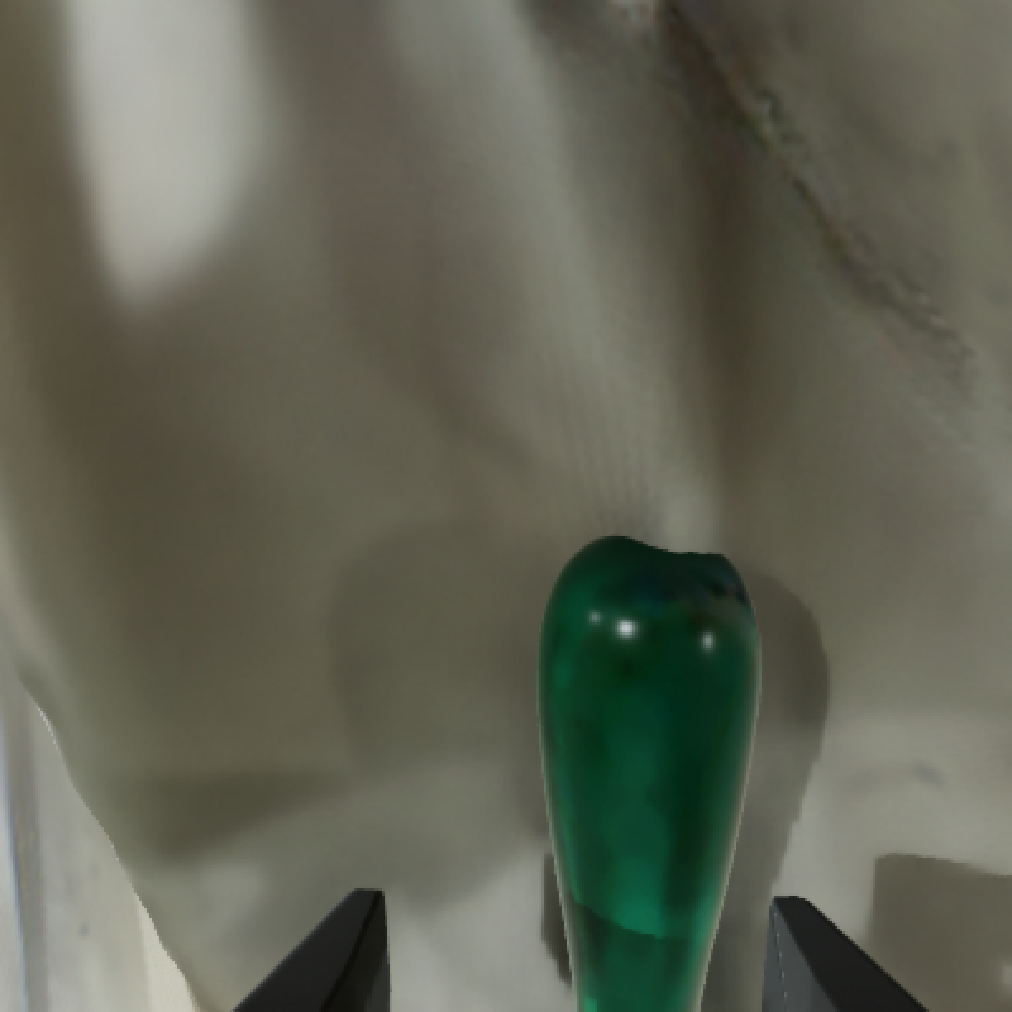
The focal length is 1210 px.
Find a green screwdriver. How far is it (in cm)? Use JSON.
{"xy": [648, 793], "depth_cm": 10.8}
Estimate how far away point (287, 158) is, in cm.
10.6
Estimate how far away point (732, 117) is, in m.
0.10
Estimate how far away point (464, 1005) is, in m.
0.14
